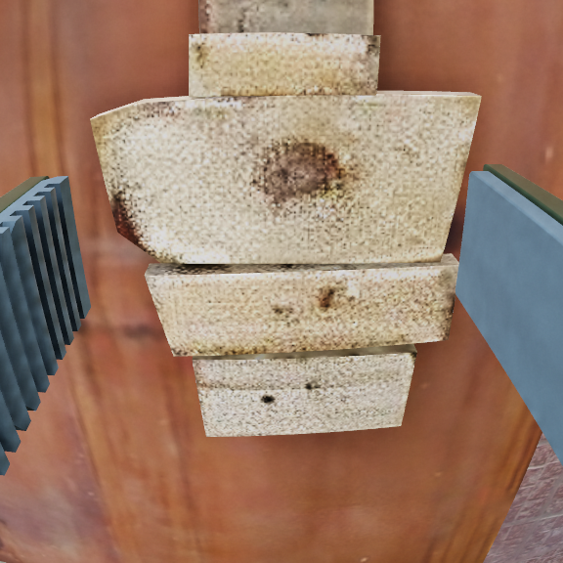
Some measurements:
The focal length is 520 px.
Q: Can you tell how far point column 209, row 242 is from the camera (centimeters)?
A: 14.4 centimeters
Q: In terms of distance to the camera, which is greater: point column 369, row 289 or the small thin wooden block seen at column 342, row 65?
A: point column 369, row 289
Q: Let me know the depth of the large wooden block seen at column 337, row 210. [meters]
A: 0.141 meters
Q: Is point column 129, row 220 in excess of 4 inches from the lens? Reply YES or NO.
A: YES
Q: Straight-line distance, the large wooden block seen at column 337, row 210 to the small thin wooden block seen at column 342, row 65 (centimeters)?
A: 3.9 centimeters
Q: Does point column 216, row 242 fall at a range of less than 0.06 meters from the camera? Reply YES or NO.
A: NO
